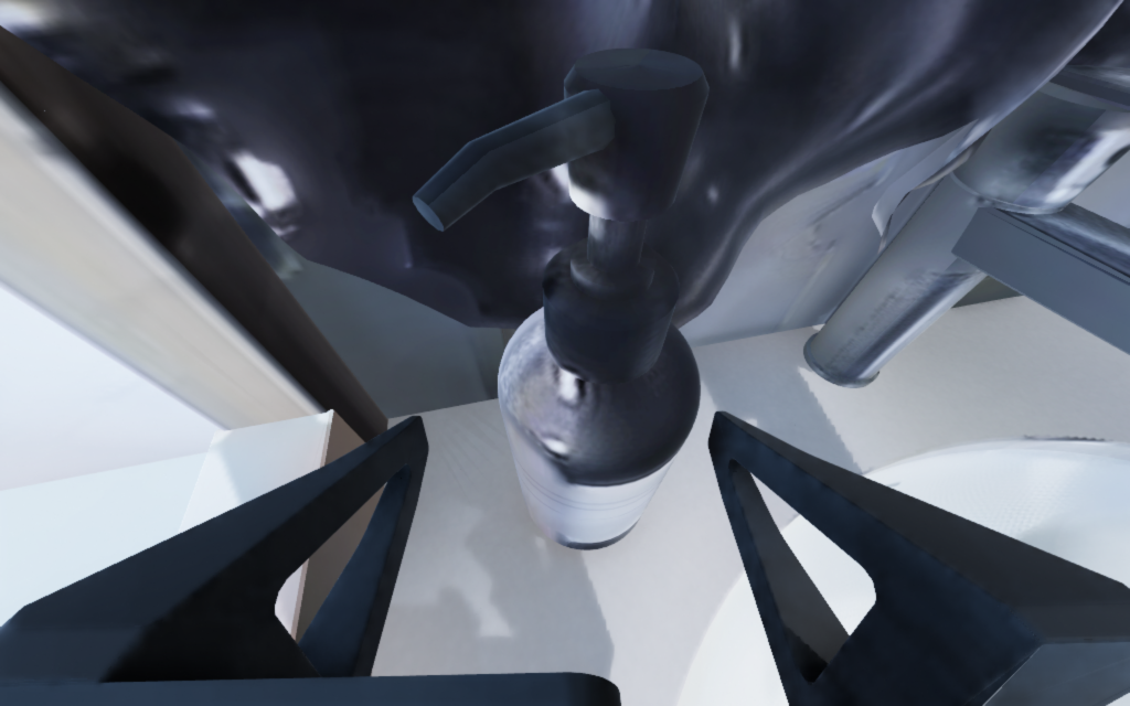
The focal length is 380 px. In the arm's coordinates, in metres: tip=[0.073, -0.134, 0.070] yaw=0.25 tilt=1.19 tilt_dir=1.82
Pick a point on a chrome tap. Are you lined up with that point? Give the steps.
Chrome tap: pixel (1027, 175)
Where the gripper would land, going straight down: (567, 507)
Offset right in the image ≈ 0.162 m
Offset up in the image ≈ 0.072 m
Image right, in the arm's axes = (cos(yaw), sin(yaw)) = (cos(0.25), sin(0.25)) = (0.969, 0.247)
Image up, in the arm's axes = (-sin(yaw), cos(yaw)) = (-0.247, 0.969)
Move = offset right · image right + offset up · image up = 0.162 · (0.969, 0.247) + 0.072 · (-0.247, 0.969) = (0.139, 0.110) m
Target = tip + move = (0.073, -0.134) + (0.139, 0.110) = (0.212, -0.024) m
Distance to move = √(0.139² + 0.110²) = 0.177 m
Lined up (within 0.02 m)? 0.177 ≥ 0.02, so no
